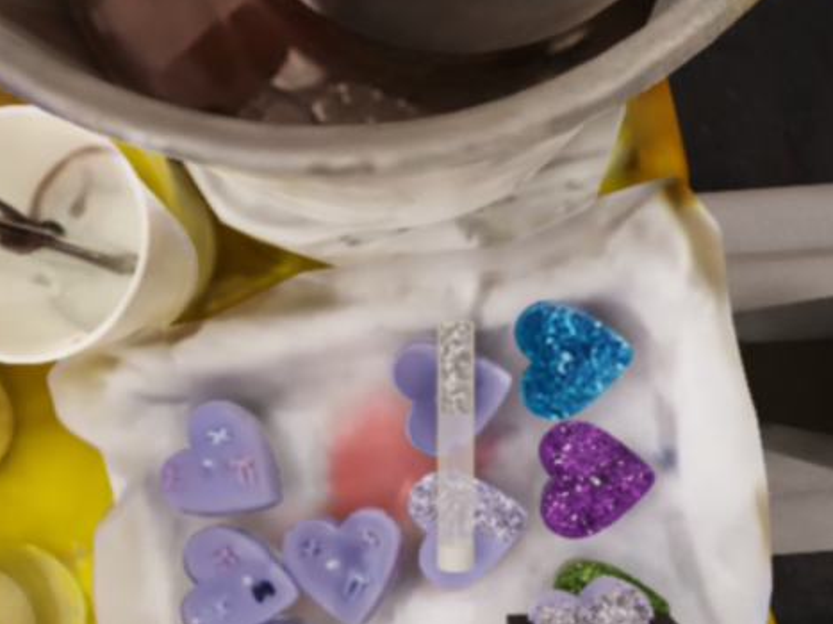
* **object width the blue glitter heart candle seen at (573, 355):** 36 millimetres.
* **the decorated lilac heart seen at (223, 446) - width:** 36 millimetres.
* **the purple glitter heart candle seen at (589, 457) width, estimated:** 35 millimetres.
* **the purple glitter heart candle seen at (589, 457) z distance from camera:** 210 millimetres.
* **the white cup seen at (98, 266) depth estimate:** 207 millimetres.
